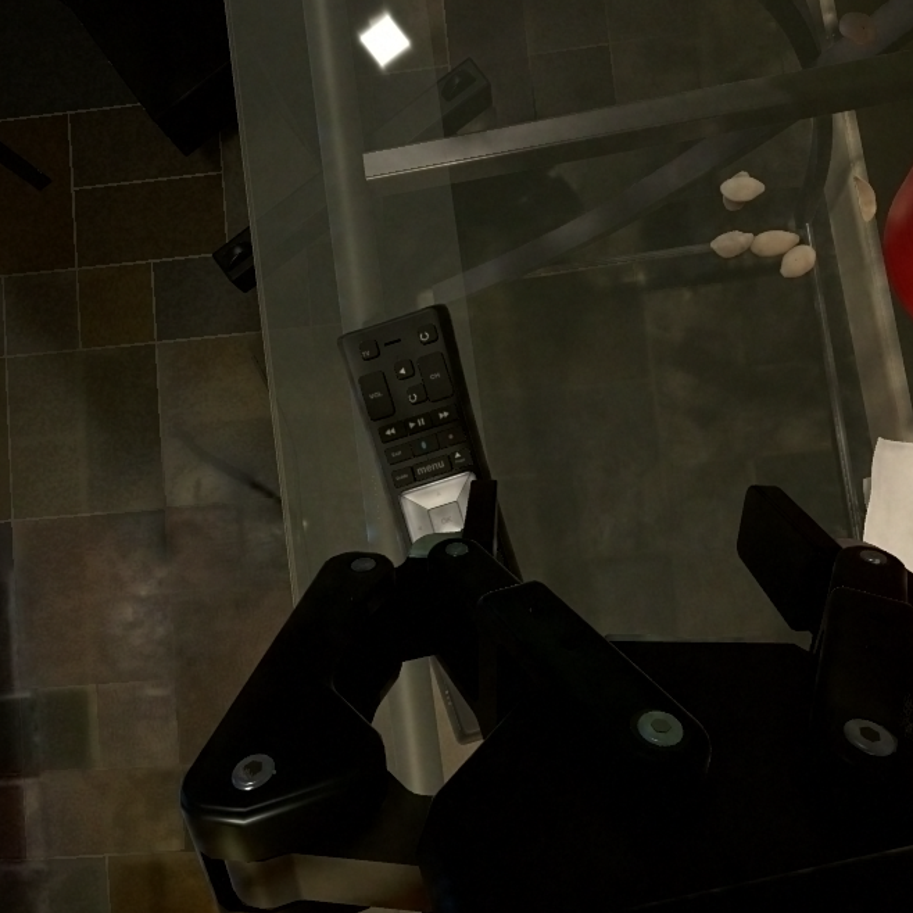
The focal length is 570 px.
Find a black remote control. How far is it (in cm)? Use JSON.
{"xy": [410, 383], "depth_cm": 24.8}
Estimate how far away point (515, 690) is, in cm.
10.1
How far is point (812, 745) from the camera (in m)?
0.071
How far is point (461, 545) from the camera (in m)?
0.117
